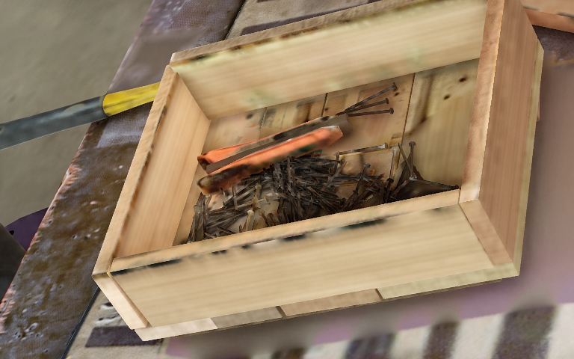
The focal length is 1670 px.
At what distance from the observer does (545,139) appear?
1310 millimetres

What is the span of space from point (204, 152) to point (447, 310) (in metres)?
0.314

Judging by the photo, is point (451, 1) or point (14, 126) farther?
point (14, 126)

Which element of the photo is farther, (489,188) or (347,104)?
(347,104)

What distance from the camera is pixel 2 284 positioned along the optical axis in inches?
80.33

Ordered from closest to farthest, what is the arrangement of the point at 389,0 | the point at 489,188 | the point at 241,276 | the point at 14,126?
the point at 489,188 < the point at 241,276 < the point at 389,0 < the point at 14,126

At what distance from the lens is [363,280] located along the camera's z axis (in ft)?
4.035

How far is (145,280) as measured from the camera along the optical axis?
1.276 metres

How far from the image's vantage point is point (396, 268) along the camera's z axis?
1.214 meters

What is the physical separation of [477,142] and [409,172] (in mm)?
121

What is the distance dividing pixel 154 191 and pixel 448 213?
29.9cm

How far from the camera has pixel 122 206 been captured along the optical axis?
52.33 inches

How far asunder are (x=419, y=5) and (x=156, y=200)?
0.265m

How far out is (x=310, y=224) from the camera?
1.208 metres

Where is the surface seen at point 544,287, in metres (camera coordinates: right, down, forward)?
(0.185, 0.078, 1.202)

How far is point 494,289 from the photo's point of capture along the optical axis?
1223mm

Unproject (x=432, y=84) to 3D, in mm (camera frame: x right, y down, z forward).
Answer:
(119, -78, 1370)
